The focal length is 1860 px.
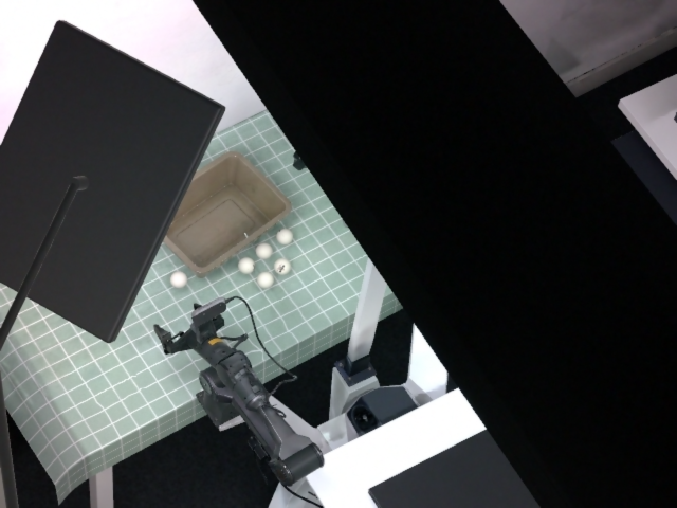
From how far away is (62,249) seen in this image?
3.228 m

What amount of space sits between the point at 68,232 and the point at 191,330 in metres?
0.922

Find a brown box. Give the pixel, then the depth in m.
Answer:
(255, 201), 4.538 m

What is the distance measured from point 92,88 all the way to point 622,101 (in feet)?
6.601

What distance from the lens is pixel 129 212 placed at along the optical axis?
3.192 metres

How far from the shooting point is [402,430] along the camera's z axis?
4166 mm

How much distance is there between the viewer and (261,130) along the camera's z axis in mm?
4672

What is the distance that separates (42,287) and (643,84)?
300.5 centimetres

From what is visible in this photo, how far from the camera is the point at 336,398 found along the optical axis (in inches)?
170.48

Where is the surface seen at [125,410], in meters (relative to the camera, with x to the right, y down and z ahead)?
(-0.484, 0.354, 4.222)

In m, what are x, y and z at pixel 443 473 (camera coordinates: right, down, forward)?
(0.232, 0.483, 4.097)

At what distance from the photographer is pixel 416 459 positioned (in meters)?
4.130

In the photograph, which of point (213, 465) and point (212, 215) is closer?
point (212, 215)

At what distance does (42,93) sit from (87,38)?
0.411ft

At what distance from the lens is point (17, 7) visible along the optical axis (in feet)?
12.486

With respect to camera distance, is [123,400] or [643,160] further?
[643,160]

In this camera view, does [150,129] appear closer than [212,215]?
Yes

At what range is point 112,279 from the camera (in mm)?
3211
